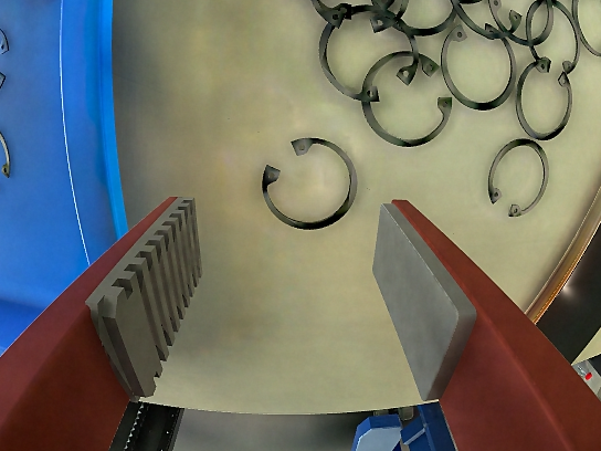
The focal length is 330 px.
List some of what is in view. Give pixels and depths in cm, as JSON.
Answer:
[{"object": "ring", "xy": [352, 192], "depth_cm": 12.1}]

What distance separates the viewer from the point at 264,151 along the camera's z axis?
0.116 metres

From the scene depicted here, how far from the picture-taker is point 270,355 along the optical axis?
15.6 centimetres

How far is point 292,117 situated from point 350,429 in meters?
1.609

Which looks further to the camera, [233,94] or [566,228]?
[566,228]

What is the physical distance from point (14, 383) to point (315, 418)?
153.0cm

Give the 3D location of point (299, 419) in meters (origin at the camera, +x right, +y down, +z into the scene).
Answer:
(0.003, 0.866, 1.296)

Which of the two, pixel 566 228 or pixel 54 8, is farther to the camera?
pixel 566 228

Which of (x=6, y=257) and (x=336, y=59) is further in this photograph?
(x=6, y=257)

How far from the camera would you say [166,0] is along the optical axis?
0.092m

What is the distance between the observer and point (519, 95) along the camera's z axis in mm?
104

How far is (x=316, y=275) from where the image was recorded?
0.450 feet

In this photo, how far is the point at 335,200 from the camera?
0.124m

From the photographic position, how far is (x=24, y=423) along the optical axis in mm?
19

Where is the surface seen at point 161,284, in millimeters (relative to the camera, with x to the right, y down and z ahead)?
(-23, 10, 51)

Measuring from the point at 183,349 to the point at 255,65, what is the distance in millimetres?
138

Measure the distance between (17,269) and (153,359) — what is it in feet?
0.521

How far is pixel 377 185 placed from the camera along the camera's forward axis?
0.400ft
